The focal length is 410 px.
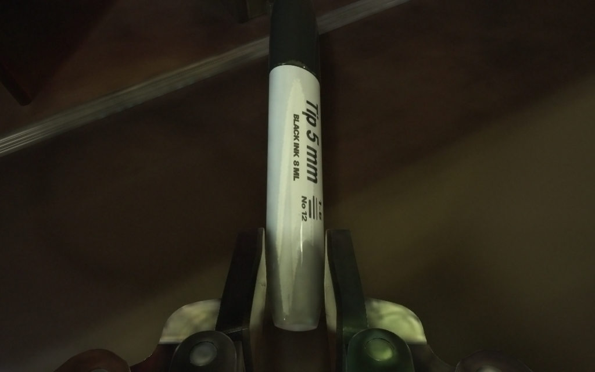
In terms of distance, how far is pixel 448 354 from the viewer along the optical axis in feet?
0.437

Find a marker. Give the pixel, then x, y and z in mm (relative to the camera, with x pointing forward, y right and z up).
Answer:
(290,217), at (117, -2, -9)

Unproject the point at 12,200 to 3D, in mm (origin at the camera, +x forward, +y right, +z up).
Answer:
(171, -120, -6)

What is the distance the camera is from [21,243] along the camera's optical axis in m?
0.160

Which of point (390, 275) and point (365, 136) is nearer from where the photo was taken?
point (390, 275)

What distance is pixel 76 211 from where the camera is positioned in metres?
0.167

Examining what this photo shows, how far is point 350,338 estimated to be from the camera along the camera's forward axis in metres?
0.083

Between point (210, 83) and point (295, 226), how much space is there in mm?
119

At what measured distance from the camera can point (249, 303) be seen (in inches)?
3.48

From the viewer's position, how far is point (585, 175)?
0.556ft

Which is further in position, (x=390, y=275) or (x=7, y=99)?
(x=7, y=99)

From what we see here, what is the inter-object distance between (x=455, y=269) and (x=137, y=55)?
7.23 inches

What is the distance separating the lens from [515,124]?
18.6 cm

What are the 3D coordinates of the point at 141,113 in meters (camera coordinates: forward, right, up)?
(0.197, -0.076, 0.035)

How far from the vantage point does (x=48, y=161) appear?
0.597ft

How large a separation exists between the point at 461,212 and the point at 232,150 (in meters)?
0.100

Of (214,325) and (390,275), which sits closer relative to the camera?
(214,325)

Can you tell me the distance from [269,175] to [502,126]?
0.121m
